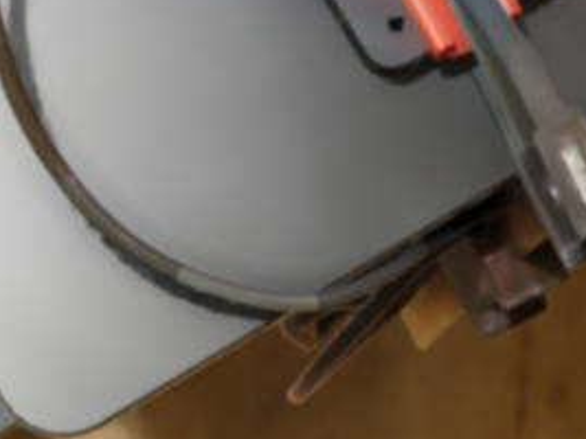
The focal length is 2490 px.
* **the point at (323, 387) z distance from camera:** 1445 mm
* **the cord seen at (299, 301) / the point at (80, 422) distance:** 70 mm
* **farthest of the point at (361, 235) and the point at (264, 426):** the point at (264, 426)
